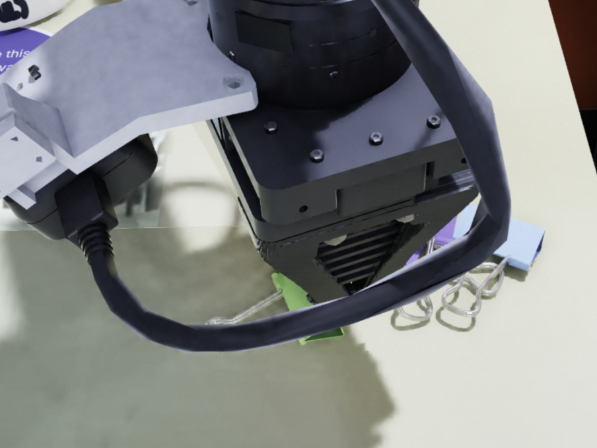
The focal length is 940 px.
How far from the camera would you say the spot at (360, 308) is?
184 mm

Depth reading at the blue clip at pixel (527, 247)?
355 mm

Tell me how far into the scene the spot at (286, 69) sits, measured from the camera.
239 mm

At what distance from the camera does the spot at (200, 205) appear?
392 mm

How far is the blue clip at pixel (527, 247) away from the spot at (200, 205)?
134 mm

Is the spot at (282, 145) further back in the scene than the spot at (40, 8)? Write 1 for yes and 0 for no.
0

